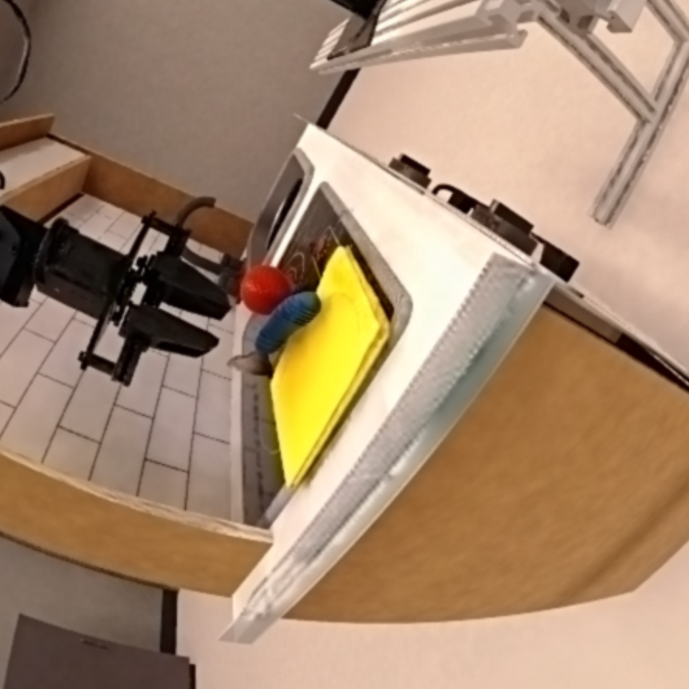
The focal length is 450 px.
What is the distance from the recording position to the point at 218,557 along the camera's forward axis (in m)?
0.24

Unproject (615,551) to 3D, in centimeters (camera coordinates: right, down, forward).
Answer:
(25.1, 20.5, 34.6)

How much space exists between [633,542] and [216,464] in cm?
39.5

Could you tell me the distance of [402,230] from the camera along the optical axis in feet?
0.76

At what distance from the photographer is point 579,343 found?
0.19 m

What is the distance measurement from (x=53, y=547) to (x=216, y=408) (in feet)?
0.73

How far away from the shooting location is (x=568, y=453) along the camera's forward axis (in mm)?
231

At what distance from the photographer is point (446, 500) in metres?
0.23

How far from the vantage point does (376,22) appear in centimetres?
23.9

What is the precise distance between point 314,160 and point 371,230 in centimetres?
28.9

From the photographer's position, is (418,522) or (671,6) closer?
(418,522)

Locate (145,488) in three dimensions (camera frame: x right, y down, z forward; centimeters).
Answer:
(-14.7, 11.1, 30.7)

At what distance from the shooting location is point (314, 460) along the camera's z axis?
23.0 cm

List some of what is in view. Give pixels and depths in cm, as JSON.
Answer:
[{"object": "blue handled spoon", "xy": [287, 323], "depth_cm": 27.9}, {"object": "red strawberry", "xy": [266, 294], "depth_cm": 34.3}, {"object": "yellow folded cloth", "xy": [349, 320], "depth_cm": 22.8}]

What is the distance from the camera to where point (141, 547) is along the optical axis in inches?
9.05

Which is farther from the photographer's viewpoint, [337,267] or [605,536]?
[605,536]

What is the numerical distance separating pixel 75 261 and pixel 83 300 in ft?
0.08

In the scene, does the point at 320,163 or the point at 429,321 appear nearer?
the point at 429,321
